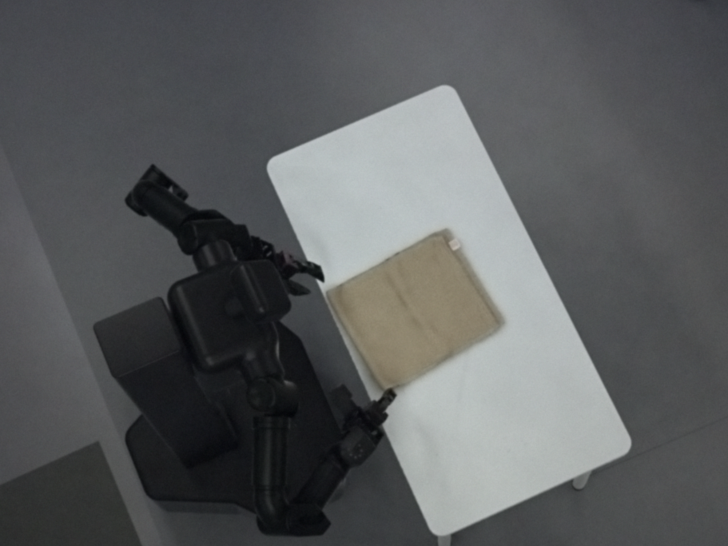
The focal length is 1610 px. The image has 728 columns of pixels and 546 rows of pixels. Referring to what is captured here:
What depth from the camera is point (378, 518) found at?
201.60 inches

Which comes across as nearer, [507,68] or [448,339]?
[448,339]

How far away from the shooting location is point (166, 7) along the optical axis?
570.8cm

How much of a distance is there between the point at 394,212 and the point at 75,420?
4.535 ft

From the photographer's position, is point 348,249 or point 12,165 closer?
point 348,249

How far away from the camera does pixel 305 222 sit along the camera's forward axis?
4.604 m

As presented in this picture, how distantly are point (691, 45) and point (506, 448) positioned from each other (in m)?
1.910

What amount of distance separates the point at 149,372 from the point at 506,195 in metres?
1.261

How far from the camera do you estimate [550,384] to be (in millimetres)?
4427

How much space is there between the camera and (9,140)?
5.571m

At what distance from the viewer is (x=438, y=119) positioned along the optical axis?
468.1 cm

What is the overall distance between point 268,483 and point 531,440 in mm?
861

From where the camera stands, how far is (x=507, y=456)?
14.346ft

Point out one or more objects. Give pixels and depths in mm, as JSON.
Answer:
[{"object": "beige towel", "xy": [412, 296], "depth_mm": 4504}]

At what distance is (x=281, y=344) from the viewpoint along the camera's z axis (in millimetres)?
4990

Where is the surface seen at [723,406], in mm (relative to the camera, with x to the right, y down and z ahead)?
(1161, 431, 5193)

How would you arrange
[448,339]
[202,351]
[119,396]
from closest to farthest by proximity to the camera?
[202,351]
[448,339]
[119,396]

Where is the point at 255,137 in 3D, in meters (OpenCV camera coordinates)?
(-0.374, -0.465, 5.542)
